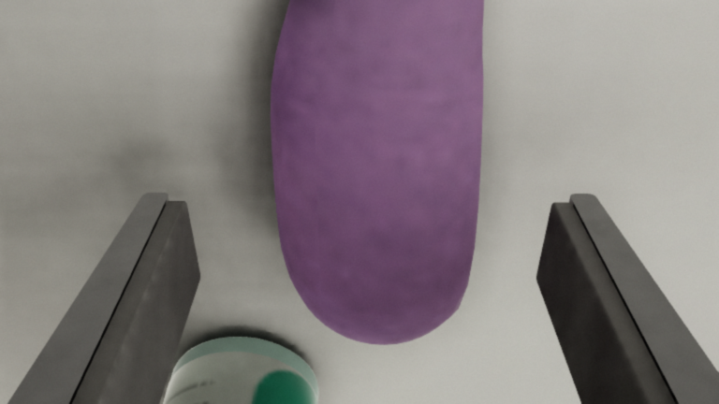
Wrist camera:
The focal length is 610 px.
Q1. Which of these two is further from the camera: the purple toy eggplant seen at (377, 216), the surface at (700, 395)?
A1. the purple toy eggplant seen at (377, 216)

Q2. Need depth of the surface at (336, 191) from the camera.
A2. around 9.5 cm

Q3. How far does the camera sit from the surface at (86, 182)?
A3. around 14.1 cm

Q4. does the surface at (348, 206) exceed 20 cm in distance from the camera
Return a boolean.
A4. false

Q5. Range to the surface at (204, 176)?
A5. around 14.0 cm

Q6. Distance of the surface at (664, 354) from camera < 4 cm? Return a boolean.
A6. false

